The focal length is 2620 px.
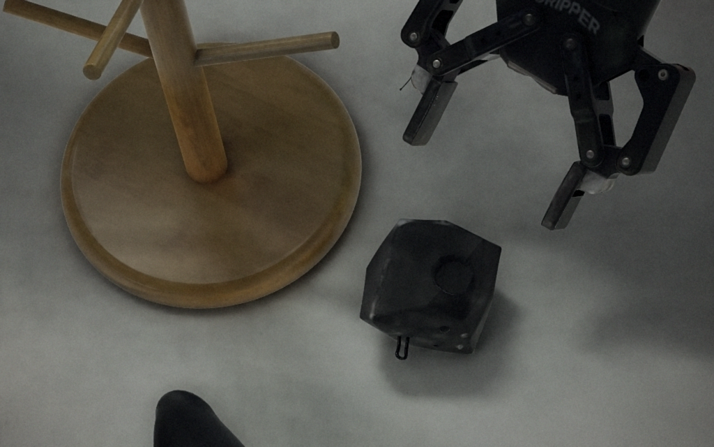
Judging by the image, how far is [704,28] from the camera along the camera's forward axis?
57.64 inches

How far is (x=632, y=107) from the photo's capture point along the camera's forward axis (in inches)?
56.84

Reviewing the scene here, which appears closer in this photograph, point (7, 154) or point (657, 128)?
point (657, 128)

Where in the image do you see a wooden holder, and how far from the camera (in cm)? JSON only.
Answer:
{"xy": [254, 126], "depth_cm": 144.2}

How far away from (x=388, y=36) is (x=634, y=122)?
0.149m

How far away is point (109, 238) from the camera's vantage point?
141.7cm

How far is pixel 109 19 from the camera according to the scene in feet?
4.927

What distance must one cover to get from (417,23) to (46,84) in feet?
0.815

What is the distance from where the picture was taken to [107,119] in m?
1.453

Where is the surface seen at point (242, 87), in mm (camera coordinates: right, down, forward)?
(-63, -75, 1455)

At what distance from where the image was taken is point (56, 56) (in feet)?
4.898

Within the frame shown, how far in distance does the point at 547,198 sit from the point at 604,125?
3.85 inches

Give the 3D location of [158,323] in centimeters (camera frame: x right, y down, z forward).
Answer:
(-10.7, 5.4, 140.6)

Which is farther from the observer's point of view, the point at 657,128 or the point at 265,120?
the point at 265,120

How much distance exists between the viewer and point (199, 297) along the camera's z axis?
139.8 centimetres

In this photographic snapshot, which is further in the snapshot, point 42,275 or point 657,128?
point 42,275

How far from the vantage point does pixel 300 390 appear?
138.0 cm

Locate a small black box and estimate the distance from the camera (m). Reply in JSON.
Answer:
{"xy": [413, 275], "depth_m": 1.346}

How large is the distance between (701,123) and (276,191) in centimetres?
23.6
